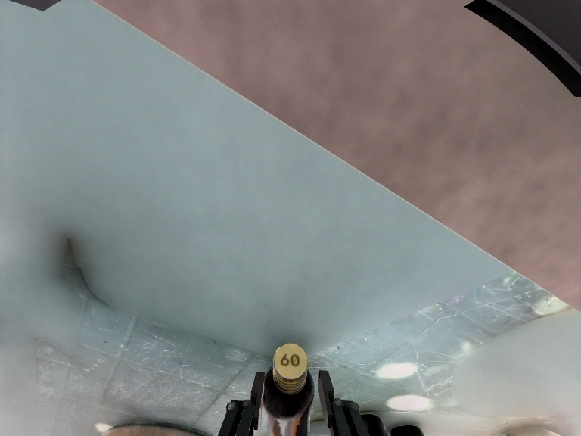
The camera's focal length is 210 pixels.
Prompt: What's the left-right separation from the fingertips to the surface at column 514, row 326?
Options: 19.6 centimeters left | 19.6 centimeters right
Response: 19.6 centimeters right

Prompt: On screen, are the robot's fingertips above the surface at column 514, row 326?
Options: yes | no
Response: no

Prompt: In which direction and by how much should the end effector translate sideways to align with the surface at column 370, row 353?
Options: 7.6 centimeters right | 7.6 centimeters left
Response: 7.6 centimeters right

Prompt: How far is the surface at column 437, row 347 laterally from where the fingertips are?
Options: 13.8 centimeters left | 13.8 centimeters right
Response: 13.8 centimeters right

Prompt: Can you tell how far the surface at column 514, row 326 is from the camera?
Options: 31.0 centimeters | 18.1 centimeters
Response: 18.1 centimeters

